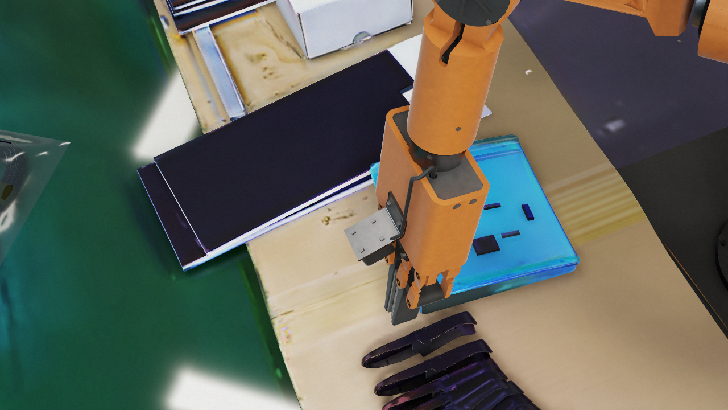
Input: Checking: how far is the black rectangular sheet seen at (245, 197) from my camera right now?
Output: 82.0 centimeters
Input: what depth is the long silver bar seen at (232, 97) at
Output: 88.6 centimeters
Input: which is nearer, point (582, 111) or the black rectangular panel seen at (187, 239)
Output: the black rectangular panel seen at (187, 239)
Input: Depth of point (419, 323) from the viewer?
Output: 74.0 centimeters
Input: What's the spatial distance between point (652, 363) and the long silver bar seen at (232, 97)?
Output: 48.3 centimeters
Input: Please estimate how far the black rectangular sheet seen at (245, 197) lies from the black rectangular panel seen at (187, 239).
Output: 6.8 centimeters
